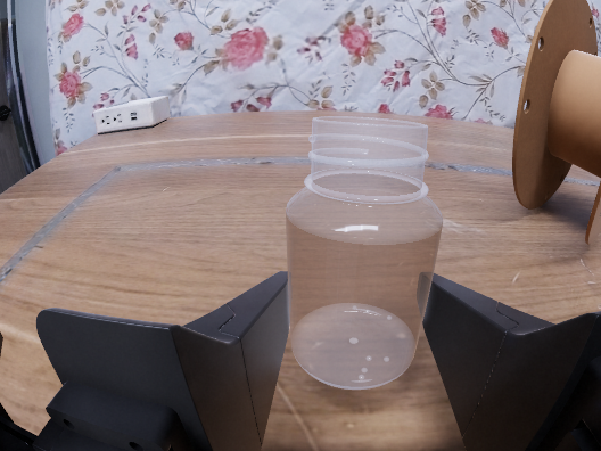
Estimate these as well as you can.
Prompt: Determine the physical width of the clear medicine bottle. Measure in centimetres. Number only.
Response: 4.0

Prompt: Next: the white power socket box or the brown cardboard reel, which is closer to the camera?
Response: brown cardboard reel

